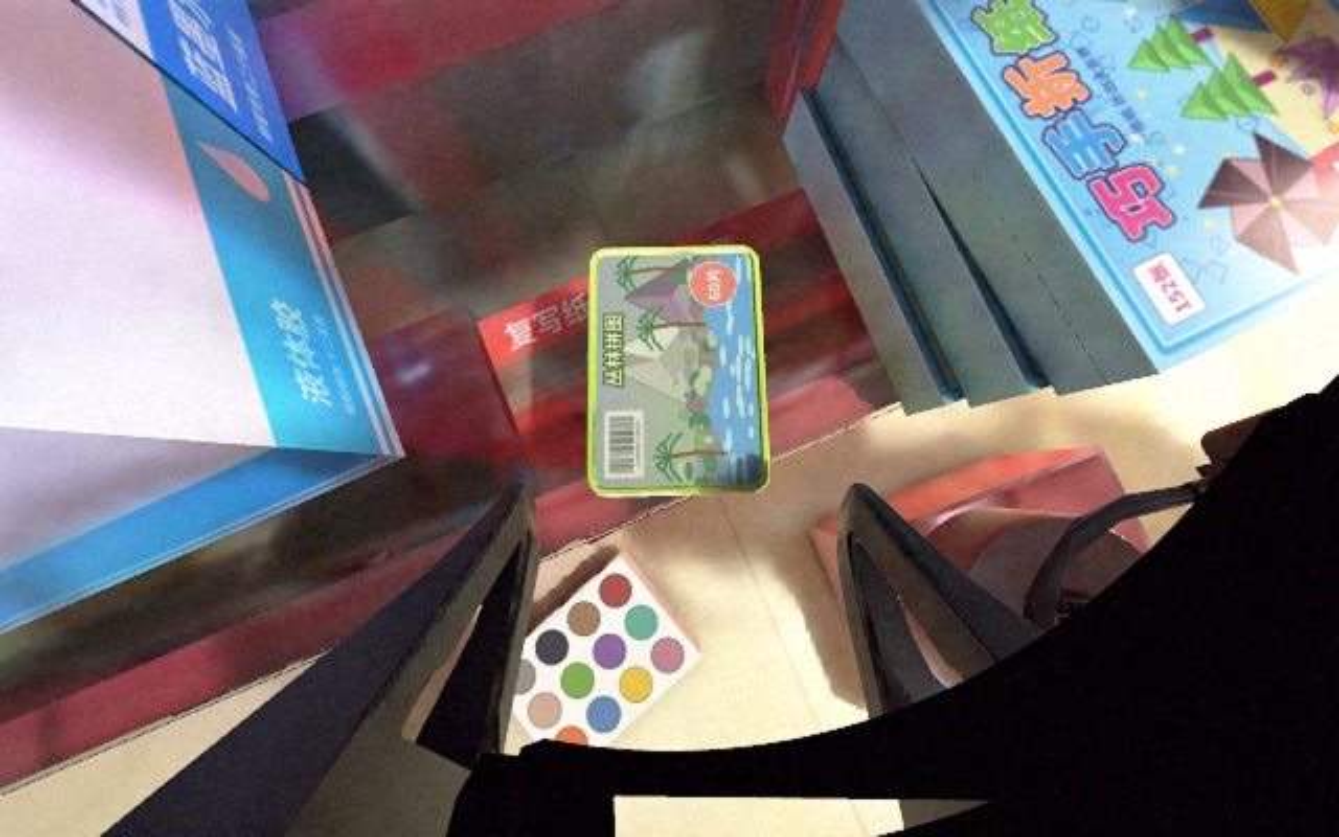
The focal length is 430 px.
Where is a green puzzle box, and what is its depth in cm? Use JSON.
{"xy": [674, 314], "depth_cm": 16.0}
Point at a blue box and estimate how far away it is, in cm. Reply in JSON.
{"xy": [909, 250], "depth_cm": 14.7}
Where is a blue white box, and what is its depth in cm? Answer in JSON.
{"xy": [201, 36], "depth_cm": 16.1}
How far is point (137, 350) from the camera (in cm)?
9.4
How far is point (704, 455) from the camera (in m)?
0.152
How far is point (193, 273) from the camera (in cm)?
11.6
